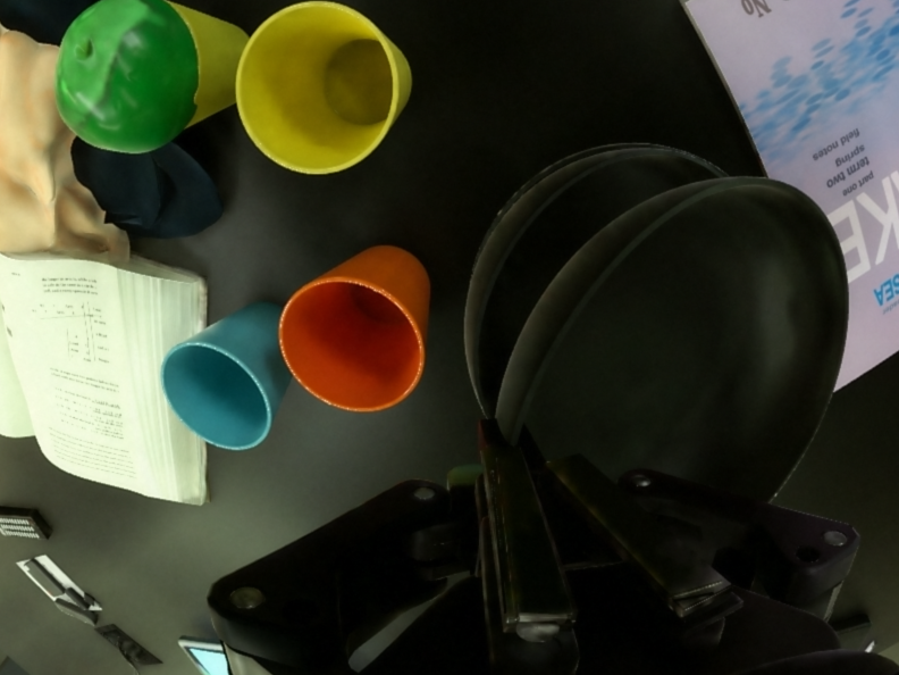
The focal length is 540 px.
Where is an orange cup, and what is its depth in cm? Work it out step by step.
Position in the image: (325, 334)
Endpoints: (347, 409), (359, 253)
Apparent size = √((359 − 347)² + (409 − 253)²) = 156 px
Actual size ≈ 8.6 cm
Depth = focal length × actual size / apparent size = 540 × 8.6 / 156 = 29.8 cm
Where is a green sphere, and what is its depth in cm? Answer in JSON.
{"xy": [133, 84], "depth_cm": 20.0}
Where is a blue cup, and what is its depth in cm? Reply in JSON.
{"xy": [240, 369], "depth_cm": 37.0}
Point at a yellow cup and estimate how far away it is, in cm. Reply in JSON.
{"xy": [308, 59], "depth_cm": 27.4}
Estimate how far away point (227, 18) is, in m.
0.299
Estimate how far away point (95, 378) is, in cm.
37.5
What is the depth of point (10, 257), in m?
0.324
